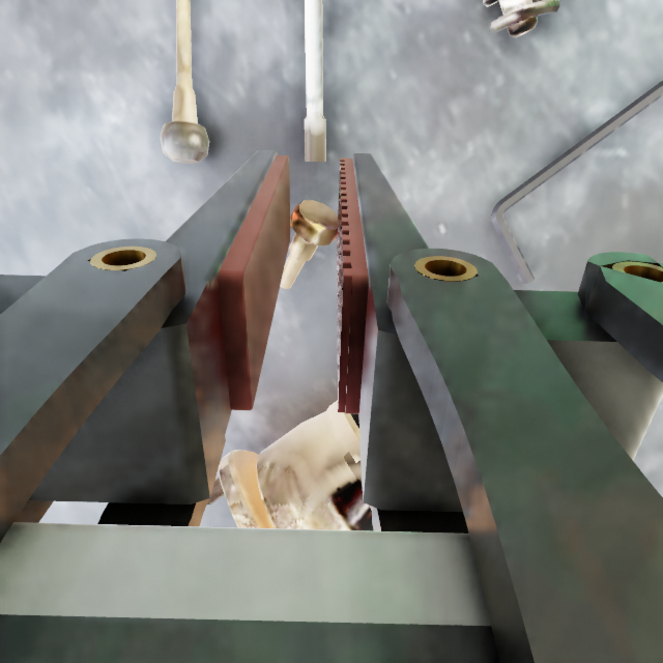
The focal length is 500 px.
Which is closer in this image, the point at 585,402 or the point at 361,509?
the point at 585,402

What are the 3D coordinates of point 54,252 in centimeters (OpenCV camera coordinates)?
(-8.4, -2.4, 15.3)

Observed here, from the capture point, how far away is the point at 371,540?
0.090 feet

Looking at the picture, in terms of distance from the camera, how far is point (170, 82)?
14.1 cm

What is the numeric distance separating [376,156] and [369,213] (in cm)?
7.5

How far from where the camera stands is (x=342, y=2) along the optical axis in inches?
5.38

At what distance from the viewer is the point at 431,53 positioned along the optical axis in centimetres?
14.0

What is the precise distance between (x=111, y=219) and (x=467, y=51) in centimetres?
11.3

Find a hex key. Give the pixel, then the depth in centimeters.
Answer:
[588,142], 14.3 centimeters

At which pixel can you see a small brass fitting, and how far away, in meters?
[307,220], 0.120 meters

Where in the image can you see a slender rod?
(318, 128)

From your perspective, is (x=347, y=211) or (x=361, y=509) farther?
(x=361, y=509)

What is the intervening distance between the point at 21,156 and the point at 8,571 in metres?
0.155

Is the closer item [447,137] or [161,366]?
[161,366]

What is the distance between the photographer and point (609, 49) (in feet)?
0.459

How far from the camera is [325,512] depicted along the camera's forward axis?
0.384ft

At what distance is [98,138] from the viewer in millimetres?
145

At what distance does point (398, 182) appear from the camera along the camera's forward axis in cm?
14.8

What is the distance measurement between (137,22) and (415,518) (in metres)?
0.147

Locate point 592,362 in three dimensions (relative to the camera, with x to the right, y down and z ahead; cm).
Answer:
(2.5, 0.3, 4.8)
